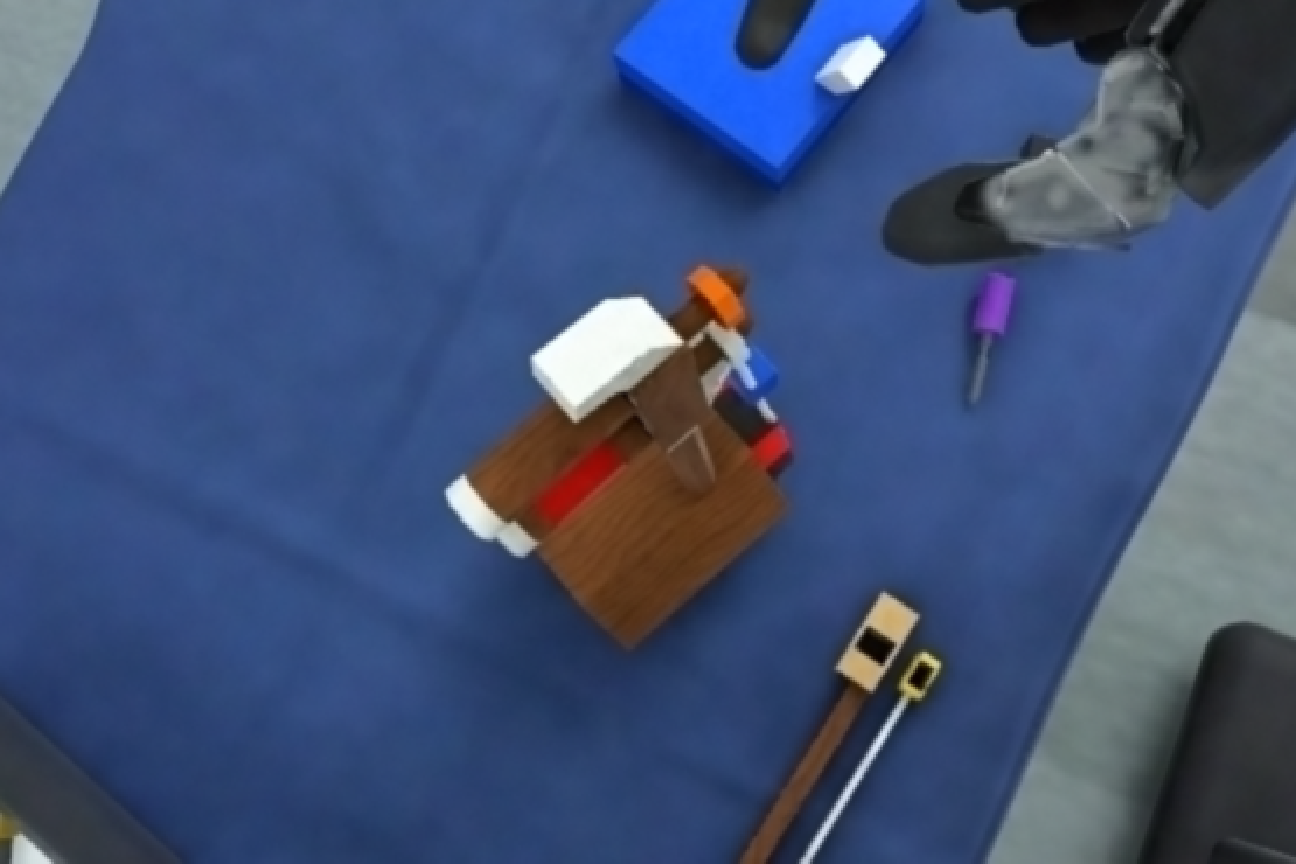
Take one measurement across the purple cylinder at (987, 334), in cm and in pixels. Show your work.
Physical span ≈ 5.9 cm
Opposite edges: (972, 403), (1000, 275)
Span in pixels = √((1000 − 972)² + (403 − 275)²) = 131 px
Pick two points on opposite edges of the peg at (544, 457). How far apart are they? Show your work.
Physical span ≈ 1.7 cm
Opposite edges: (518, 427), (562, 477)
Span in pixels = √((562 − 518)² + (477 − 427)²) = 67 px
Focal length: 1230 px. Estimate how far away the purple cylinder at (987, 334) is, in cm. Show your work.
Distance from the camera = focal length × physical span / span in pixels = 1230 × 5.9 / 131 = 55.4 cm
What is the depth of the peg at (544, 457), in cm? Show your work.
Distance from the camera = focal length × physical span / span in pixels = 1230 × 1.7 / 67 = 31.2 cm
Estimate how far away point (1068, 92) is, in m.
0.583
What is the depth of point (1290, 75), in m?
0.208
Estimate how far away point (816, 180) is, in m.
0.586
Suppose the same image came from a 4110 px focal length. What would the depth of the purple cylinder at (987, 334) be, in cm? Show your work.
Distance from the camera = focal length × physical span / span in pixels = 4110 × 5.9 / 131 = 185.1 cm
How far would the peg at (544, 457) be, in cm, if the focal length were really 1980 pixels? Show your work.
Distance from the camera = focal length × physical span / span in pixels = 1980 × 1.7 / 67 = 50.2 cm
